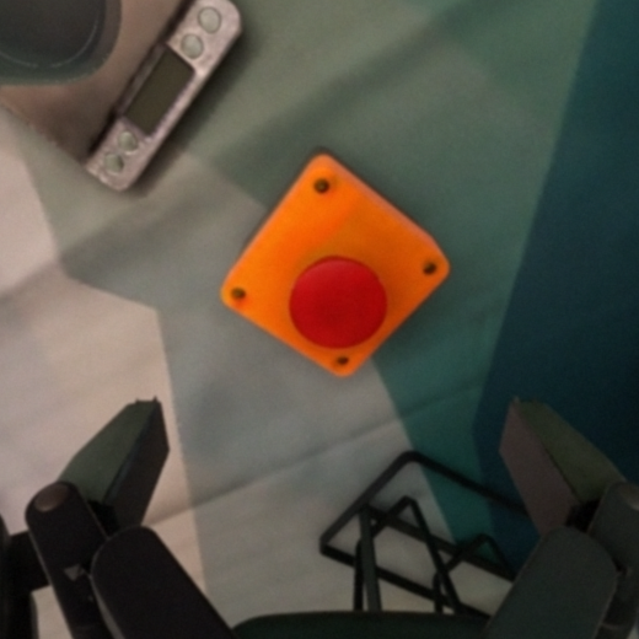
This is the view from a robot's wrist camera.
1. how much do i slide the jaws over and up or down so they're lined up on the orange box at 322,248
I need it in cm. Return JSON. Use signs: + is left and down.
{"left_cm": 0.3, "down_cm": -2.0}
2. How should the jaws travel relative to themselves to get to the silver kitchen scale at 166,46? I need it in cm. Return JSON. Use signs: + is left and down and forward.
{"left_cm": 7.3, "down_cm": -9.9, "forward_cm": 11.8}
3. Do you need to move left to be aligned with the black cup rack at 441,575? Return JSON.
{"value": false}
